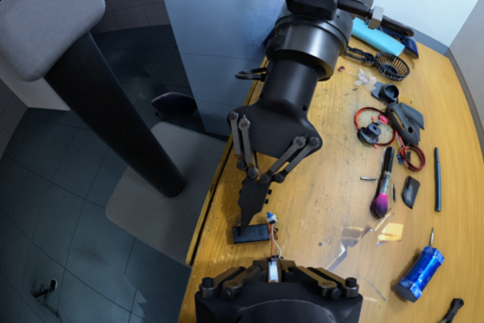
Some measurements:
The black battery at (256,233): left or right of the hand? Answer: left
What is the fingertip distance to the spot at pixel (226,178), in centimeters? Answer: 12.0 centimeters
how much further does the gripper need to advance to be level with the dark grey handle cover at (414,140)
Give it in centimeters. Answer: 6.9 centimeters
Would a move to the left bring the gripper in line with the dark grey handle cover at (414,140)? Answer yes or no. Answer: no
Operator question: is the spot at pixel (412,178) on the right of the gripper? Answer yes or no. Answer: yes
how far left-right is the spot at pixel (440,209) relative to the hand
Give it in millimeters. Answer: right: 254 millimeters
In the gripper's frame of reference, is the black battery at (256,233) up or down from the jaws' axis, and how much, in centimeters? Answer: up: 2.6 centimeters
